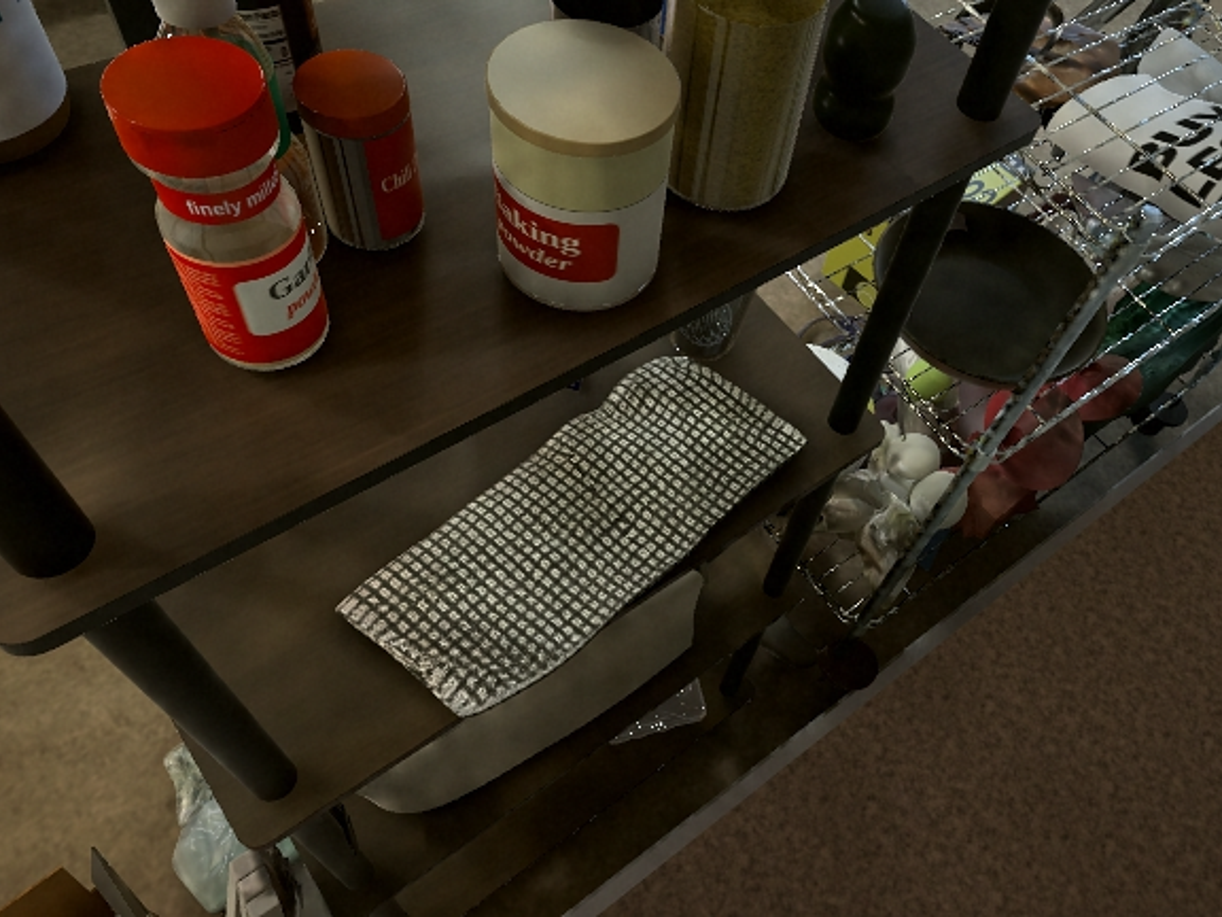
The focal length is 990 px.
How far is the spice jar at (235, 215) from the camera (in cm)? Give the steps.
Actual size ≈ 13.3 cm
Edge pixels: (164, 38), (295, 364)
Apparent size = √((295 - 164)² + (364 - 38)²) = 351 px
Depth = focal length · actual size / apparent size = 990 · 13.3 / 351 = 37.5 cm
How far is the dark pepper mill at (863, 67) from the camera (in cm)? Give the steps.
Actual size ≈ 4.6 cm
Edge pixels: (823, 59), (905, 77)
Apparent size = √((905 - 823)² + (77 - 59)²) = 84 px
Depth = focal length · actual size / apparent size = 990 · 4.6 / 84 = 54.2 cm
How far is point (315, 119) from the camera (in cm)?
41.2
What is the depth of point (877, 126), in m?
0.563
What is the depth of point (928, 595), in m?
1.680
